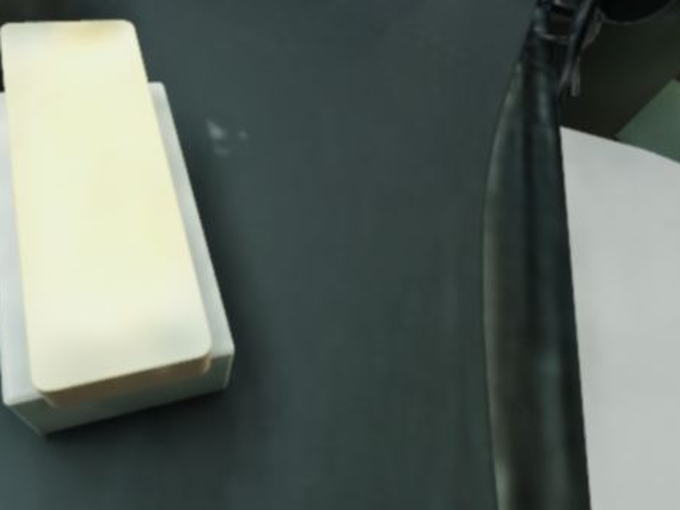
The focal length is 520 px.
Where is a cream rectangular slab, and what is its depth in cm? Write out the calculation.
Location: (101, 201)
Edge pixels: (16, 217), (177, 202)
Apparent span = sqrt((177 - 16)^2 + (217 - 202)^2) = 162 px
True span ≈ 2.5 cm
Distance = focal length * true span / apparent span = 520 * 2.5 / 162 = 8.0 cm
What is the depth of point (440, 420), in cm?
11.6
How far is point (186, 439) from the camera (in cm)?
10.4
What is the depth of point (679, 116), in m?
0.929
